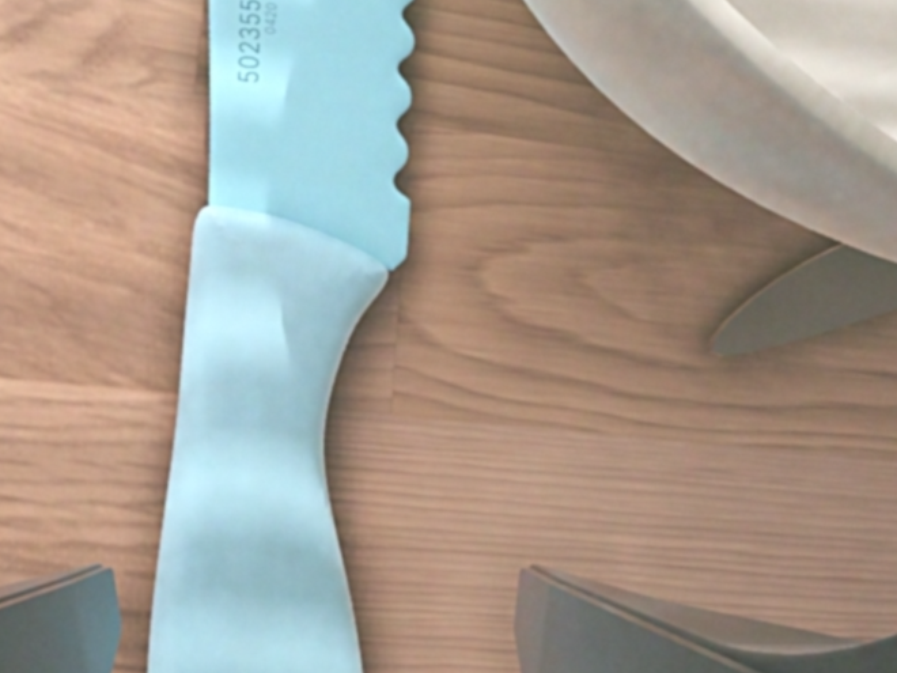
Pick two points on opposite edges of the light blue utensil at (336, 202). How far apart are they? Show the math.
True size ~ 3.4 cm
Edge pixels: (209, 194), (409, 207)
Apparent size = sqrt((409 - 209)**2 + (207 - 194)**2) = 200 px
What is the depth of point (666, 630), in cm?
7.3
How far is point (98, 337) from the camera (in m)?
0.155
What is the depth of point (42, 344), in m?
0.153
